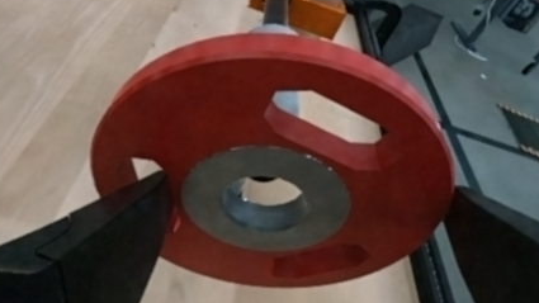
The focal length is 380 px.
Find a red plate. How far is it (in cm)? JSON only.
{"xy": [217, 93], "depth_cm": 8.1}
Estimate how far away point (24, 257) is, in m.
0.061
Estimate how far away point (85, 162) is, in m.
0.318
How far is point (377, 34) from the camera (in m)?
0.752
